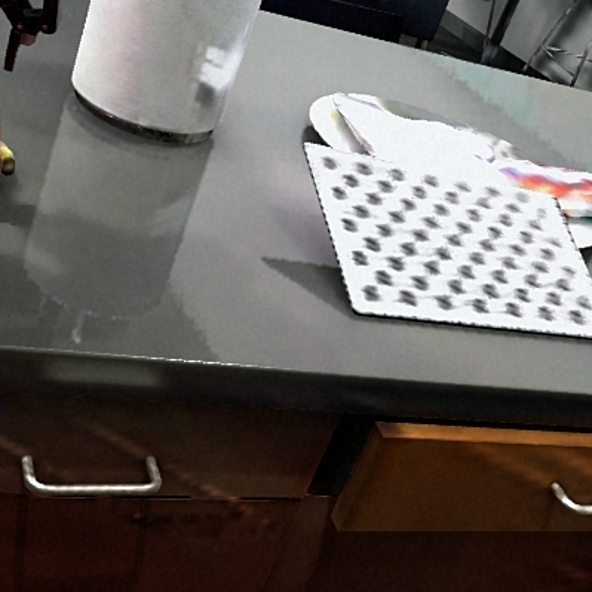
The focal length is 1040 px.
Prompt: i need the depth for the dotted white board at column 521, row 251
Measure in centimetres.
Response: 105.3 cm

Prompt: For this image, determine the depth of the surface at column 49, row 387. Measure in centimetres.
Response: 72.5 cm

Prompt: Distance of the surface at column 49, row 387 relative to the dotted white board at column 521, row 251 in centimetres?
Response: 52.9 cm

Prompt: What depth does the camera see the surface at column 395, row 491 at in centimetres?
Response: 88.5 cm

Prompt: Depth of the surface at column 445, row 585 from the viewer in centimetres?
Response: 104.7 cm

